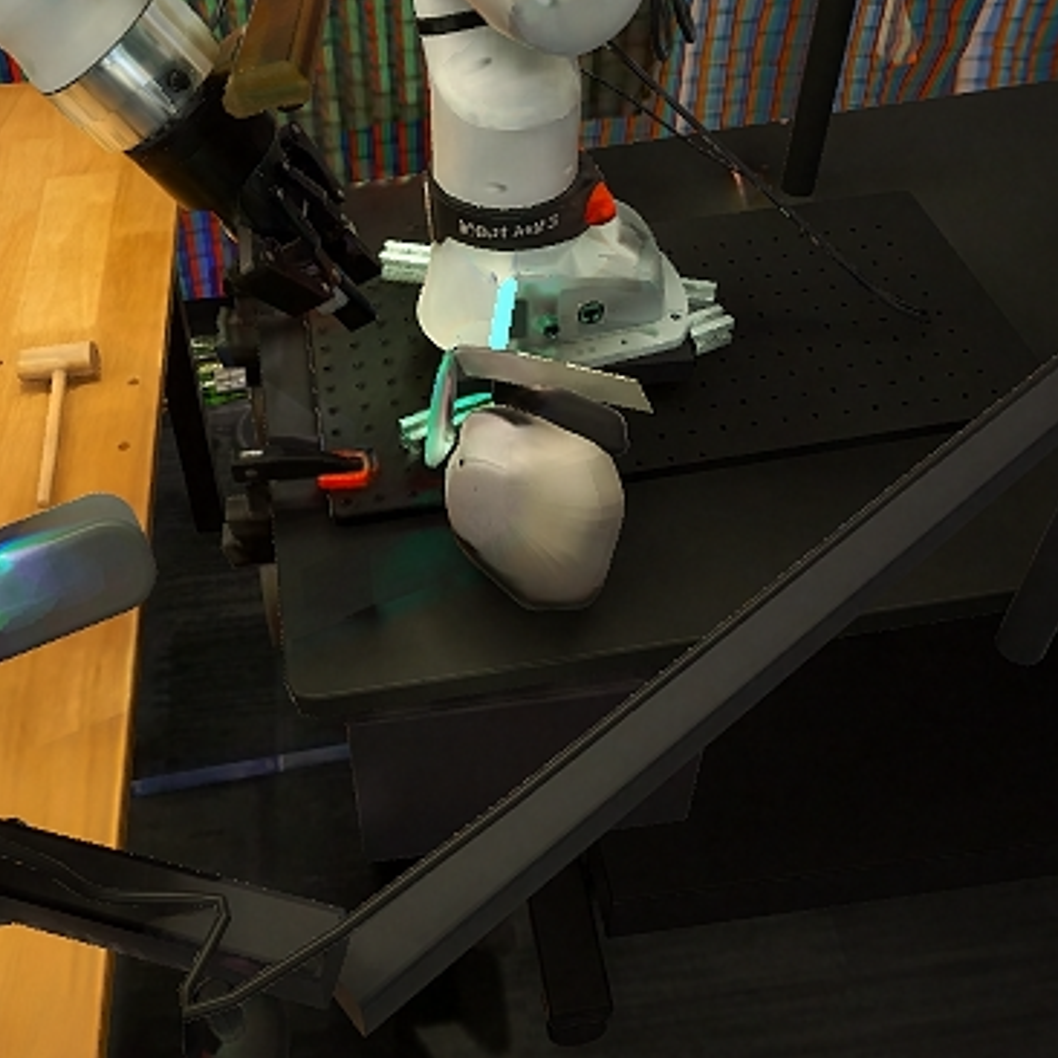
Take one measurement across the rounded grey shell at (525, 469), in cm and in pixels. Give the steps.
Actual span ≈ 15.2 cm
Edges: (497, 583), (552, 361)
Span in the image = sqrt((552 - 497)^2 + (583 - 361)^2) = 229 px
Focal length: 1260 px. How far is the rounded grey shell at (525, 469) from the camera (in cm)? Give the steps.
Depth = focal length * actual span / span in the image = 1260 * 15.2 / 229 = 83.6 cm
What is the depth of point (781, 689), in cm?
149.3
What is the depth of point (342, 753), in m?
1.668
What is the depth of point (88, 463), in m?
1.057
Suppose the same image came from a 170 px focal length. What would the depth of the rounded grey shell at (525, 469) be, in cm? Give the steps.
Depth = focal length * actual span / span in the image = 170 * 15.2 / 229 = 11.3 cm
